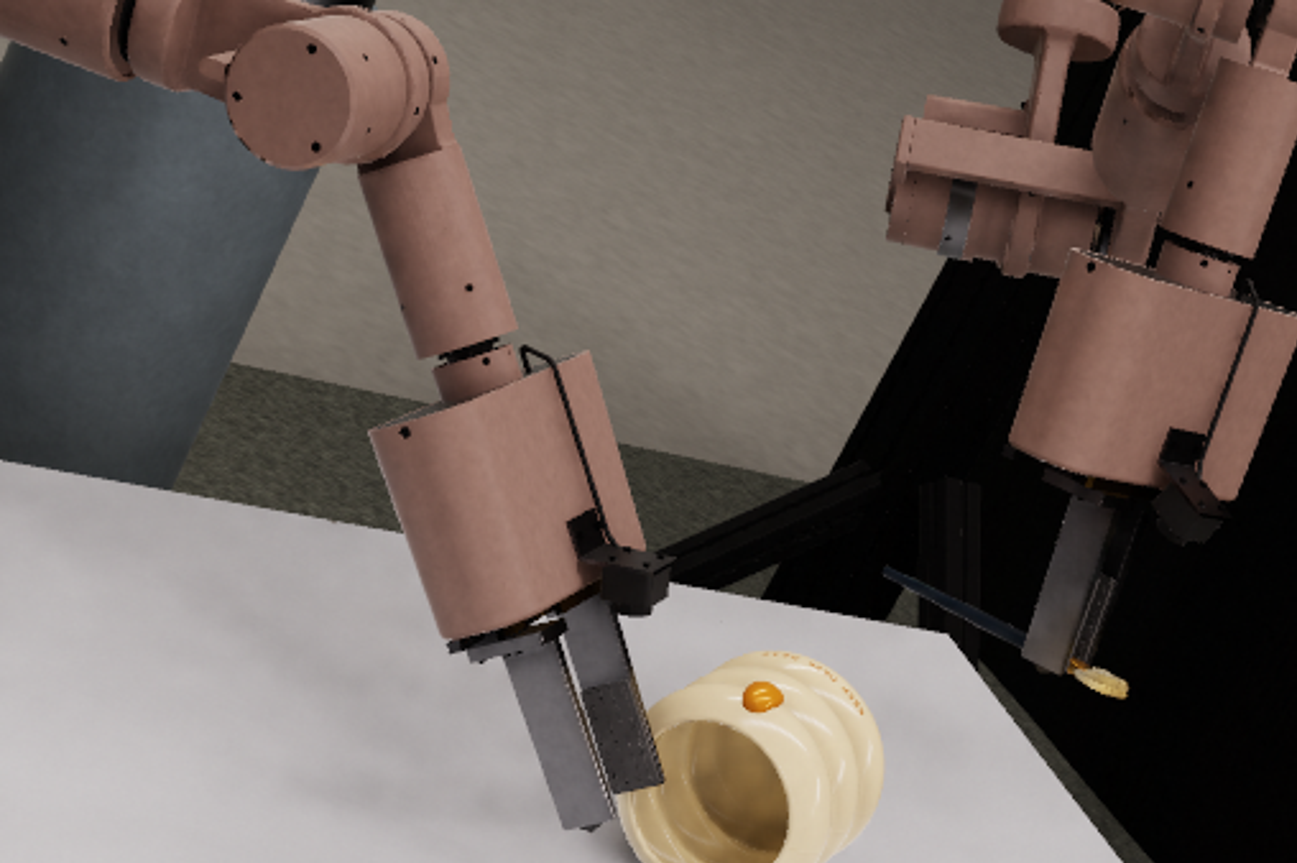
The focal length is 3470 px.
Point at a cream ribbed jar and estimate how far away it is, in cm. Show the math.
Position in the image: (741, 774)
Edges: (632, 847), (870, 713)
Apparent span = sqrt((870 - 632)^2 + (847 - 713)^2) = 273 px
Real span: about 12.8 cm
Distance = focal length * real span / apparent span = 3470 * 12.8 / 273 = 162.7 cm
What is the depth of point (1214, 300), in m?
1.607
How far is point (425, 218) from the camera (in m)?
1.487
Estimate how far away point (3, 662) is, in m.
1.493
